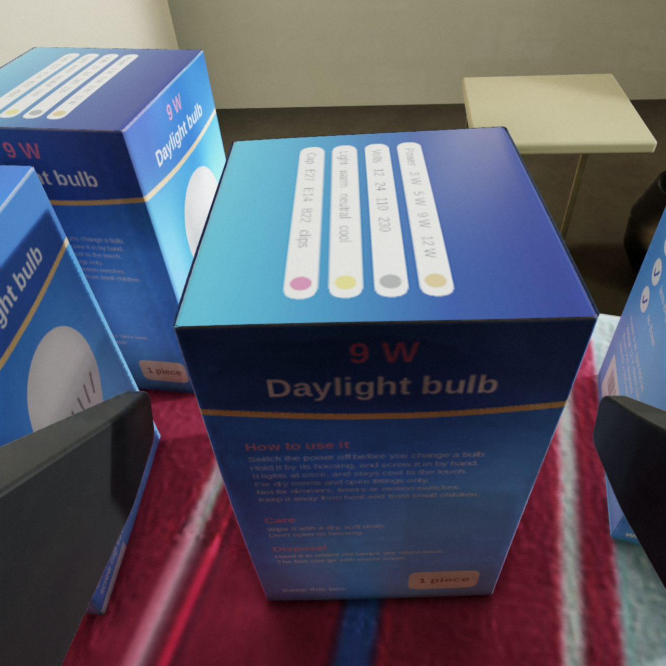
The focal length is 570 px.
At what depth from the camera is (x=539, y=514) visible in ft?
0.612

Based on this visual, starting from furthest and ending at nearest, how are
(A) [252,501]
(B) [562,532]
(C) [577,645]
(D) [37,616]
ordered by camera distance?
(B) [562,532] > (C) [577,645] > (A) [252,501] > (D) [37,616]

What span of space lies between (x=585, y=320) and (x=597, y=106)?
4.081ft

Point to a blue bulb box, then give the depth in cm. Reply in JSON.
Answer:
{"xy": [367, 262], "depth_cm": 10.1}

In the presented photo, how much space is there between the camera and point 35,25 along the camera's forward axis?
1536 mm

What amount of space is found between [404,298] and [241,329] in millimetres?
27

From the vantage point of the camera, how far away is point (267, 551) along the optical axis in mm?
148

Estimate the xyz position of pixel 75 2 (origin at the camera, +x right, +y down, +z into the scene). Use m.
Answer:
(-0.747, -0.957, 1.655)

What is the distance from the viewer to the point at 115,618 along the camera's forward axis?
0.171 m

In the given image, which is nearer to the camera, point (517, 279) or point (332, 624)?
point (517, 279)

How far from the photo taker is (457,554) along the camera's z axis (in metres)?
0.148

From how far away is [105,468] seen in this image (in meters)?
0.090

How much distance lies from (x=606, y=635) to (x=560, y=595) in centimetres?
1.5

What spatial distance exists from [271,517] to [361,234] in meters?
0.071

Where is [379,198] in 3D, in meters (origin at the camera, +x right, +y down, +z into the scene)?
(0.009, -0.027, 0.116)

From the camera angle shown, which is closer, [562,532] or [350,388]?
[350,388]

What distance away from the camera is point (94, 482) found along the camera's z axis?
8.7 centimetres

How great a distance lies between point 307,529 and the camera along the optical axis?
0.456 feet
